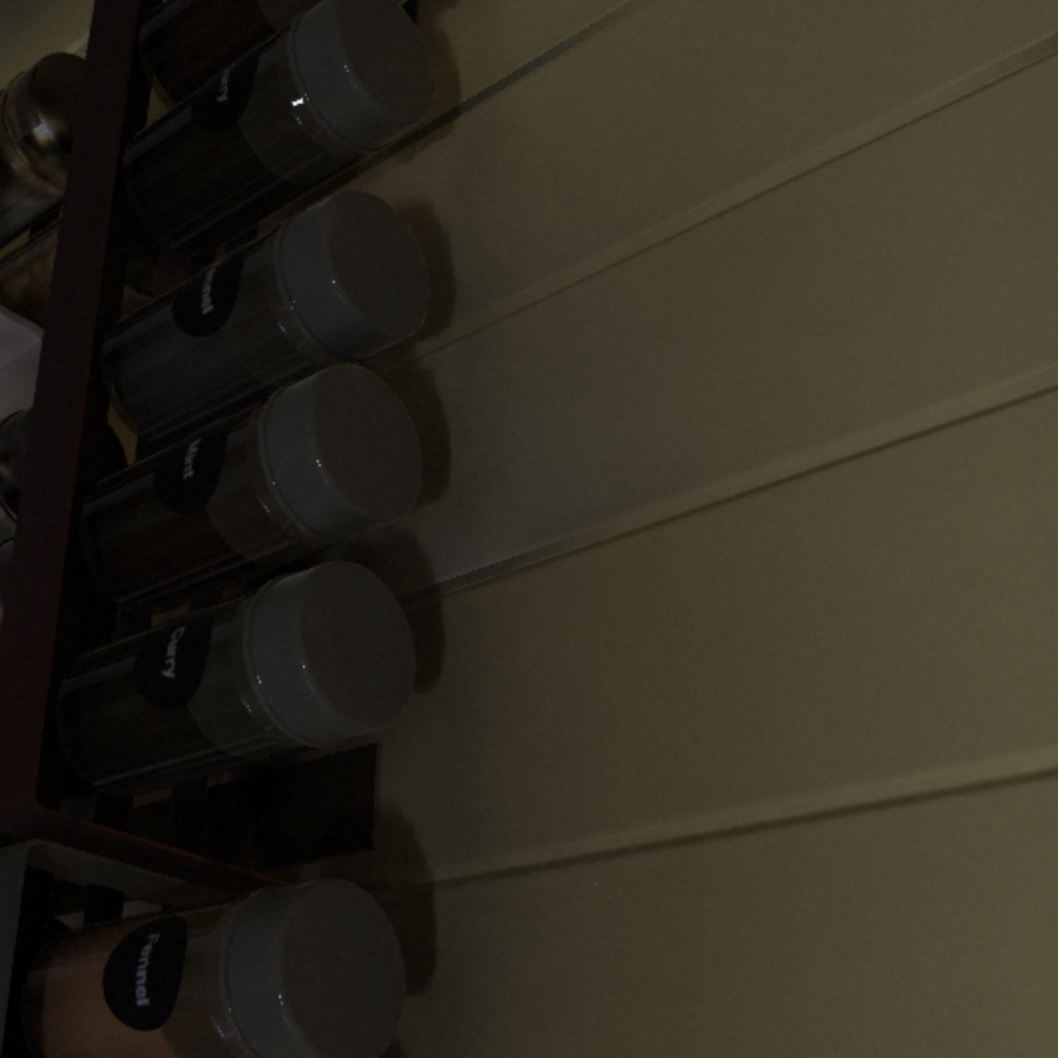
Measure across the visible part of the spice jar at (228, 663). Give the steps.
Real span ≈ 4.2 cm
Endpoints: (209, 605), (261, 762)
Span in the image = √((261 - 209)² + (762 - 605)²) = 165 px
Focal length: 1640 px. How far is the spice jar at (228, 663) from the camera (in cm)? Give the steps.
Distance from the camera = focal length × real span / span in the image = 1640 × 4.2 / 165 = 41.7 cm
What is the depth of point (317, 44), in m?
0.451
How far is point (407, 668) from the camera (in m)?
0.405
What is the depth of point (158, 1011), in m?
0.376
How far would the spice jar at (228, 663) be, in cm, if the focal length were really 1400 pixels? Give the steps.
Distance from the camera = focal length × real span / span in the image = 1400 × 4.2 / 165 = 35.6 cm
